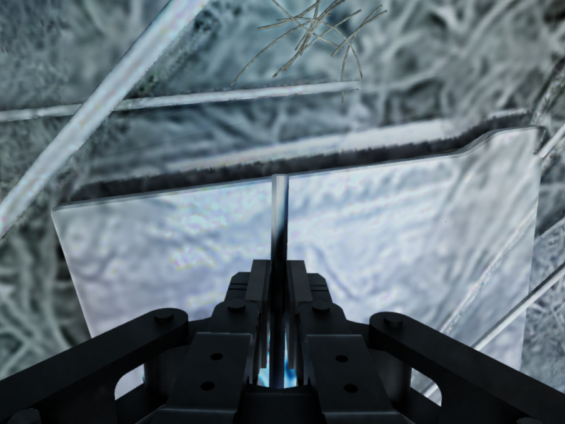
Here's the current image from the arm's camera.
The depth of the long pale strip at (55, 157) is 0.176 m.
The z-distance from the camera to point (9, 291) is 0.240 m.
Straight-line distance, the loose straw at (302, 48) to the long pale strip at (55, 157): 0.141 m.
